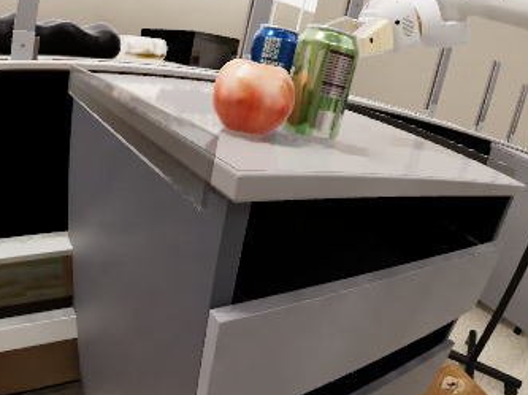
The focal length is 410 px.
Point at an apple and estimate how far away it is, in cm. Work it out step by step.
Pixel: (240, 108)
Edge pixels: (214, 90), (293, 106)
Apparent span = sqrt((293 - 214)^2 + (106 - 90)^2) = 81 px
Real span ≈ 7.4 cm
Distance = focal length * real span / apparent span = 410 * 7.4 / 81 = 37.5 cm
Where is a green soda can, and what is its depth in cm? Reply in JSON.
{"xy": [322, 91], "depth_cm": 37.6}
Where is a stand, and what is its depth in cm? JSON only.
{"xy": [512, 391], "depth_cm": 138.3}
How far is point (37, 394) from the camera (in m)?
1.00
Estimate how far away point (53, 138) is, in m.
0.74
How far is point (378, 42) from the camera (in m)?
0.49
